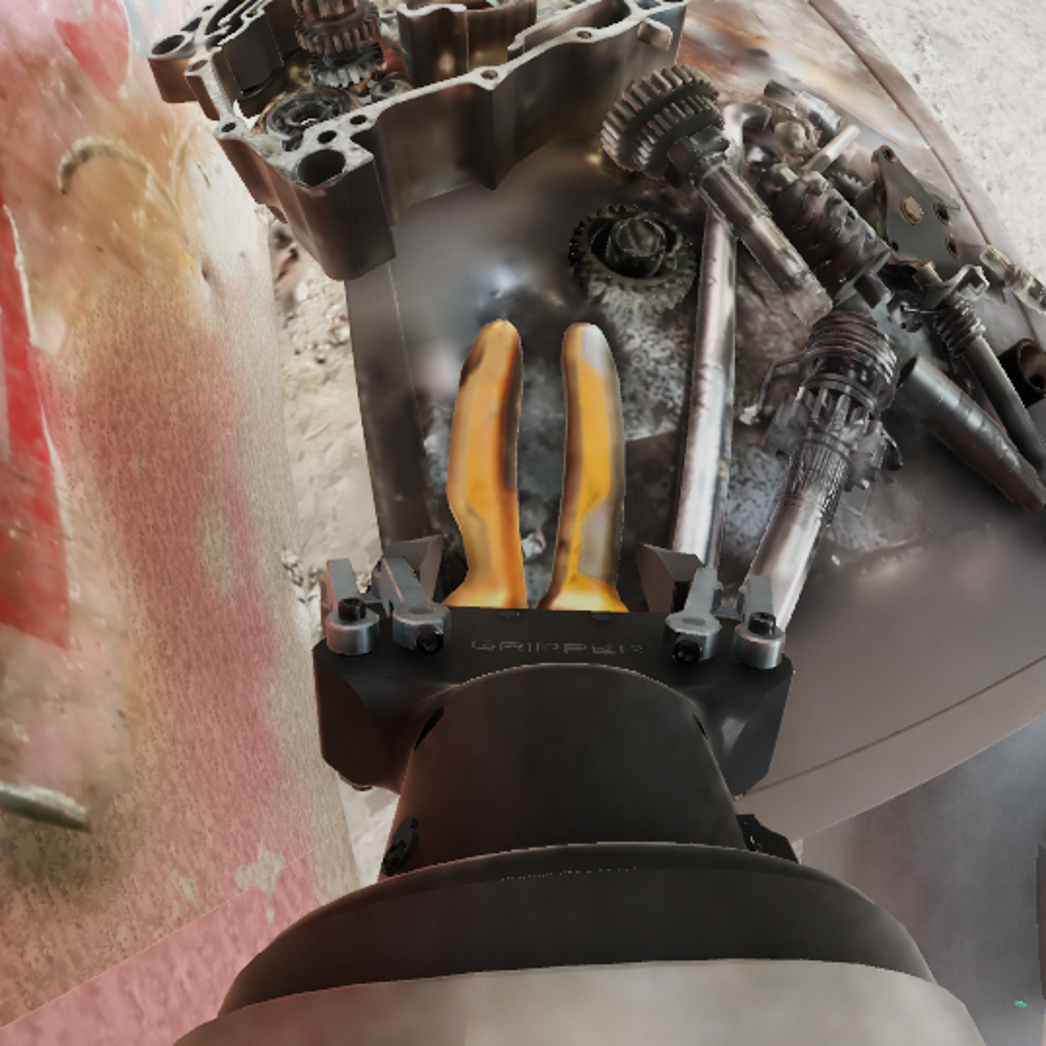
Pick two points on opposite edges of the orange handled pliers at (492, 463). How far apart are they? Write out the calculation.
Actual size ≈ 2.4 cm
Edges: (449, 463), (517, 463)
Size in pixels = 517 - 449 = 68 px
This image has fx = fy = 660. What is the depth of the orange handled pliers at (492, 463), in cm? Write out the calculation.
Depth = focal length * actual size / size in pixels = 660 * 2.4 / 68 = 23.3 cm
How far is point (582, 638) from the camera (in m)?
0.13
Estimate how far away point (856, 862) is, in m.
0.43
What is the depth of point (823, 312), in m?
0.23
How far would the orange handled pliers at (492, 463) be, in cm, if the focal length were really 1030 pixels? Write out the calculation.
Depth = focal length * actual size / size in pixels = 1030 * 2.4 / 68 = 36.4 cm
